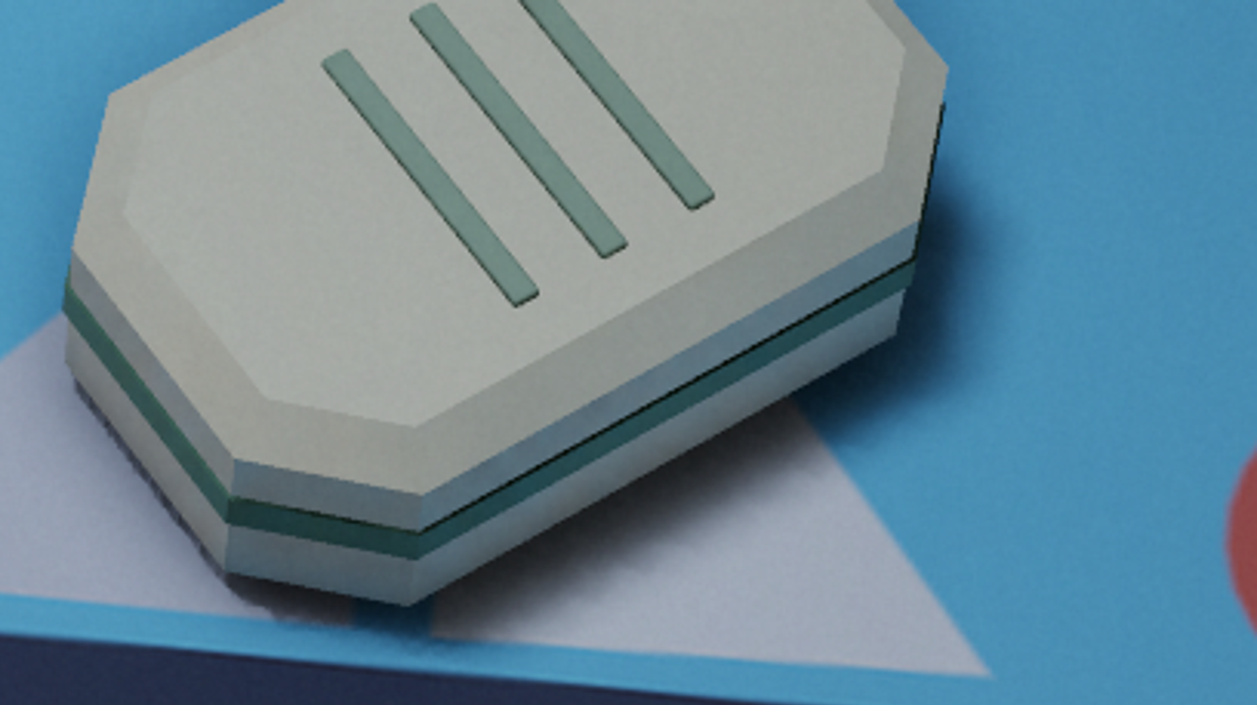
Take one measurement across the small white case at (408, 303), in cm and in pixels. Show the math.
Real span ≈ 6.4 cm
Edge pixels: (61, 303), (902, 303)
Apparent span = 902 − 61 = 841 px
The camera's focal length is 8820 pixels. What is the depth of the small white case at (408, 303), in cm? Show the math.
Depth = focal length × real span / apparent span = 8820 × 6.4 / 841 = 67.1 cm
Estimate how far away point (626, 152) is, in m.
0.661
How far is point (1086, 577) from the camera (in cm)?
67.0
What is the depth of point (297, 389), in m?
0.650
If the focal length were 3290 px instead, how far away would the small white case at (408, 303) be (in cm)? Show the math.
Depth = focal length × real span / apparent span = 3290 × 6.4 / 841 = 25.0 cm
